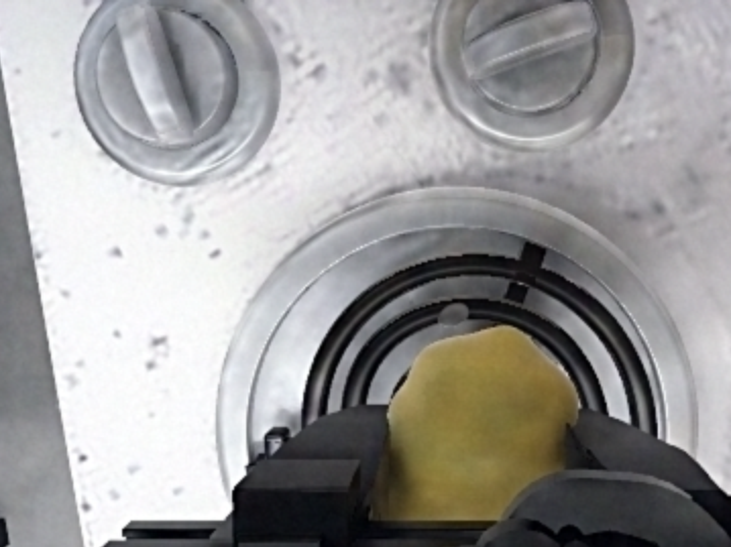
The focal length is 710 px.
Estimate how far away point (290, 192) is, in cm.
19.7
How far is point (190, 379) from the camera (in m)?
0.204
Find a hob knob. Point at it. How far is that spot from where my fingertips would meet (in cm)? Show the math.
Where the fingertips would meet: at (474, 467), depth ≈ 13.9 cm
Hob knob: at (165, 55), depth ≈ 17.6 cm
Ahead = object depth - fingertip depth = 17.6 - 13.9 = 3.7 cm
Right of the fingertips ≈ -7.5 cm
Down from the fingertips ≈ -9.4 cm
Distance = √(ahead² + right² + down²) = √(3.7² + (-7.5)² + (-9.4)²) = 12.6 cm
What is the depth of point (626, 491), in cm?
8.2
